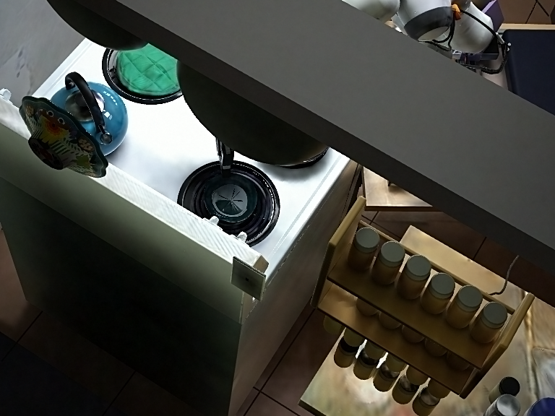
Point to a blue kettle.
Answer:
(106,135)

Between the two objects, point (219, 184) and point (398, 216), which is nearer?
point (219, 184)

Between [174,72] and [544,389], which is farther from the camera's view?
[174,72]

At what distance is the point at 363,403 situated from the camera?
7.353ft

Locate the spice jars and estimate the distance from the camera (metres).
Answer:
(418, 274), 1.598 metres

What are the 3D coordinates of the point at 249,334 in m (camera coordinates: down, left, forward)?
(0.312, 0.069, 2.514)

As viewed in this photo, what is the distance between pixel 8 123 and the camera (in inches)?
86.91

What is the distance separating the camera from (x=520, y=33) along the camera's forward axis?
9.329 ft

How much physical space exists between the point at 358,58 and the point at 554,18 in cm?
209.4

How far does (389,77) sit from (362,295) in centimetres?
63.1

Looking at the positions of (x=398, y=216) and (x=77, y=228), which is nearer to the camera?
(x=77, y=228)

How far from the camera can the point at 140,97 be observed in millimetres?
2560

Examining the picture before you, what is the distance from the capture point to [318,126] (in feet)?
3.597

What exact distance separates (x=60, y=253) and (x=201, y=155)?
48.4 cm

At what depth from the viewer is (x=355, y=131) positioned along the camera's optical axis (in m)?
1.075

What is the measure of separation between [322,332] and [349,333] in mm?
1395

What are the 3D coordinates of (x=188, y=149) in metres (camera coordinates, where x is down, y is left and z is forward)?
(-0.145, 0.220, 2.506)

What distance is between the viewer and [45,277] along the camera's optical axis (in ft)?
9.534

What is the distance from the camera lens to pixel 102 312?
2.857 m
